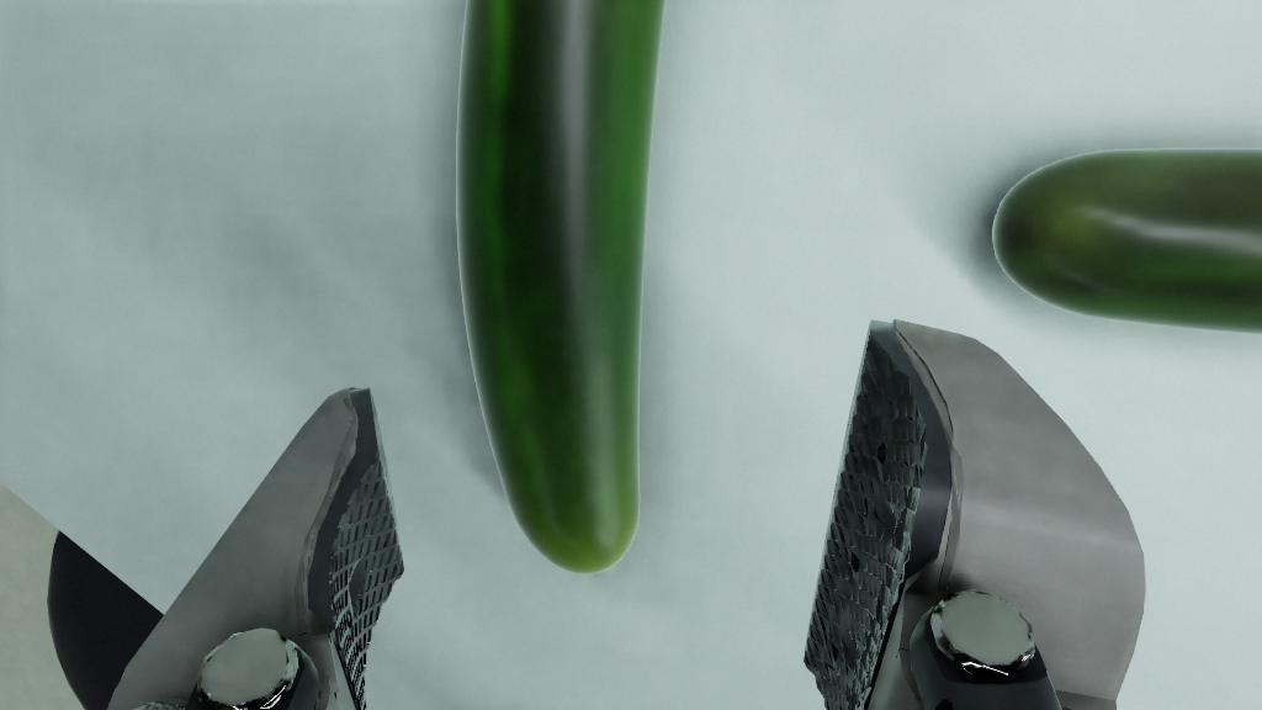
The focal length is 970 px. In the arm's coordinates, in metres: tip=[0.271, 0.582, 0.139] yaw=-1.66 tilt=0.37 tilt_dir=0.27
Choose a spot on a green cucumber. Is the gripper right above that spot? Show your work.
Green cucumber: at (577, 310)
Going straight down, the gripper lands at: (668, 250)
Offset right in the image ≈ -0.014 m
Offset up in the image ≈ -0.003 m
Image right, in the arm's axes = (cos(yaw), sin(yaw)) = (cos(-1.66), sin(-1.66)) = (-0.089, -0.996)
Image up, in the arm's axes = (-sin(yaw), cos(yaw)) = (0.996, -0.089)
Move = offset right · image right + offset up · image up = -0.014 · (-0.089, -0.996) + (-0.003) · (0.996, -0.089) = (-0.002, 0.014) m
New position = tip + move = (0.271, 0.582) + (-0.002, 0.014) = (0.269, 0.596) m
Length of the move = √((-0.002)² + 0.014²) = 0.014 m
Lined up (within 0.02 m)? 0.014 < 0.02, so yes
